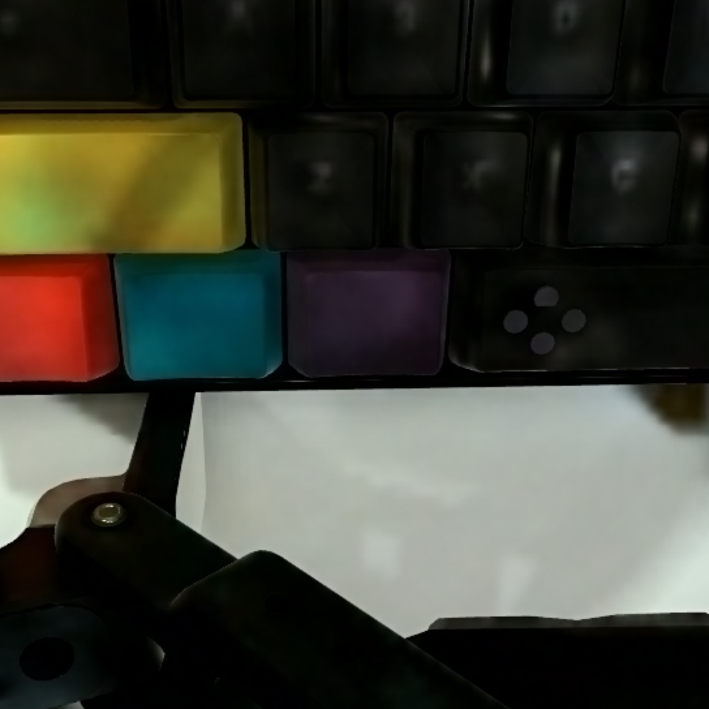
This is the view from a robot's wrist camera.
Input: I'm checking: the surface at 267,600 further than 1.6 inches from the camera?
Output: yes
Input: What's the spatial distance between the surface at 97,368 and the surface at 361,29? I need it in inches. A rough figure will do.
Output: 2 inches
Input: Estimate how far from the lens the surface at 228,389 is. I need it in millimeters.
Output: 146 millimeters
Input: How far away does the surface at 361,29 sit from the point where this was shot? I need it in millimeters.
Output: 115 millimeters
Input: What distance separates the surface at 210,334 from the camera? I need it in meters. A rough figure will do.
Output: 0.13 meters
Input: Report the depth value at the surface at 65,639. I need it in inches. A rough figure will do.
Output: 4 inches
